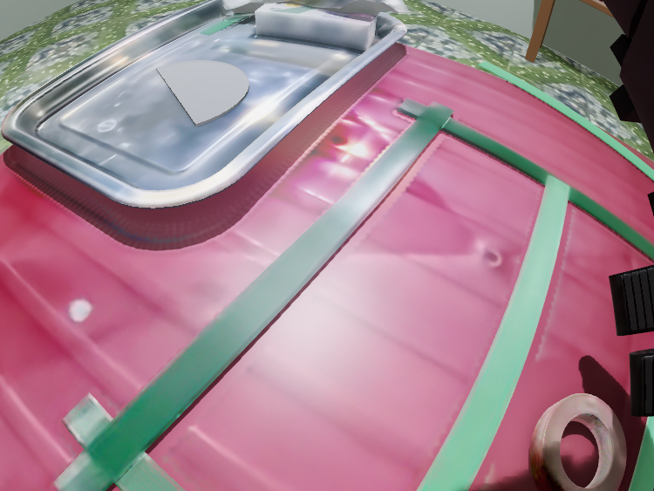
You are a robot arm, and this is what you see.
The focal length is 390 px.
Query: So how far away from us is the surface at (x=243, y=323) in this picture?
Result: approximately 140 millimetres
Query: How far does the camera sit from the grey half disc at (x=209, y=90)?
Result: approximately 239 millimetres
Query: Based on this photo, what's the distance between the long green strip at (x=637, y=164) and the grey half disc at (x=209, y=90)?
Result: approximately 330 millimetres
Query: What depth does the camera see the steel tray at (x=117, y=136) at?
Result: approximately 208 millimetres
Query: Camera distance of the long green strip at (x=637, y=164)?
Result: approximately 249 millimetres
Query: Determine whether the surface at (x=146, y=421) is located at a distance greater than 200 millimetres from the camera. (Y/N)
Result: N
Query: What's the z-distance of the surface at (x=71, y=147) from the camera?
Result: approximately 203 millimetres
Query: Need to know the nearer one: the surface at (x=552, y=452) or the surface at (x=87, y=66).
Result: the surface at (x=552, y=452)
